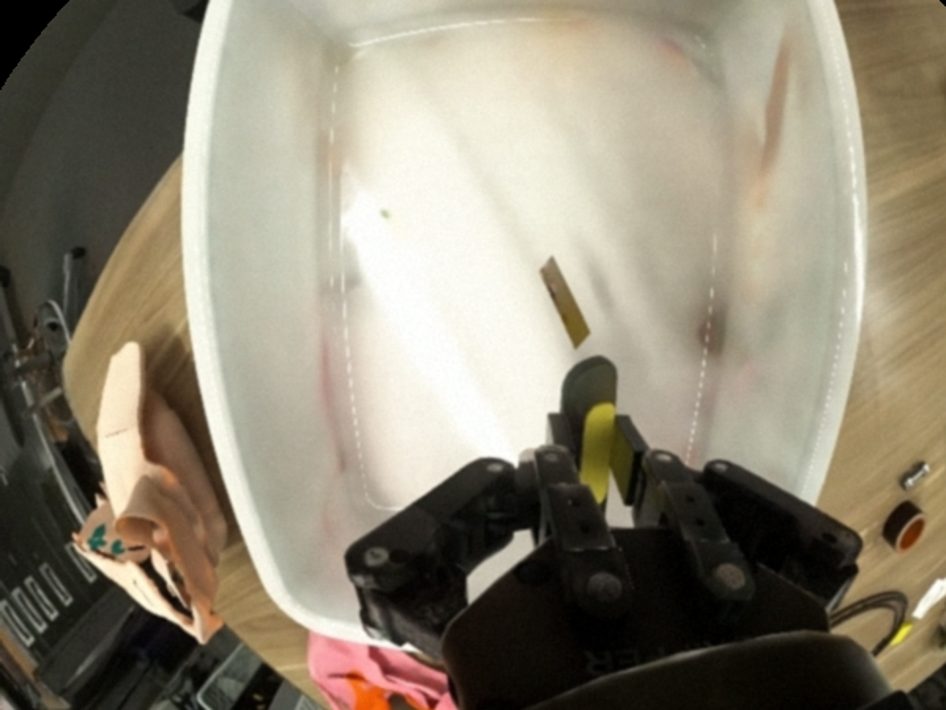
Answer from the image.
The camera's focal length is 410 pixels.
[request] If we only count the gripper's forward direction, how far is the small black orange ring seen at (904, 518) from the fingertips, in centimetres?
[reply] 4.2
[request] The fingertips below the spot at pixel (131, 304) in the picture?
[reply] yes
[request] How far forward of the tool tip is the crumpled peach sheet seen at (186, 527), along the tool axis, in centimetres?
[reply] 0.9
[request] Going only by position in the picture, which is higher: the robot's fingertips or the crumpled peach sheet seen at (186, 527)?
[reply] the robot's fingertips
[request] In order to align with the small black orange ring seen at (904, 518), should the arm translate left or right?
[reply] right
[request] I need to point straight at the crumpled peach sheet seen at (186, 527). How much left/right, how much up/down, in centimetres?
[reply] 25.8 left / 8.6 down
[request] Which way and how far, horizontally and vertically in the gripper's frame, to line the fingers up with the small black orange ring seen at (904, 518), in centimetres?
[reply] 31.5 right / 10.2 down
